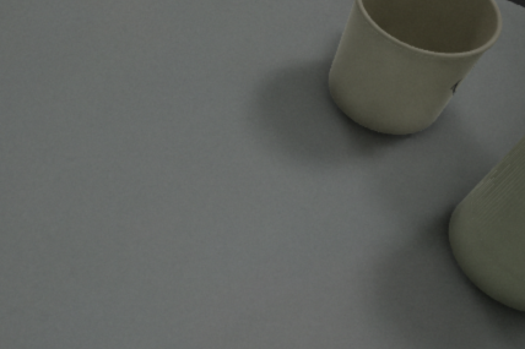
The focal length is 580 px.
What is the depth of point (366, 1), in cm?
41.4
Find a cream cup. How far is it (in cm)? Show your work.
Location: (422, 65)
Edges: (353, 3), (459, 85)
Apparent size = √((459 - 353)² + (85 - 3)²) = 134 px
True size ≈ 8.9 cm
Distance = focal length · true size / apparent size = 580 · 8.9 / 134 = 38.5 cm
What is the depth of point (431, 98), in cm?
38.2
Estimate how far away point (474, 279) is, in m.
0.35
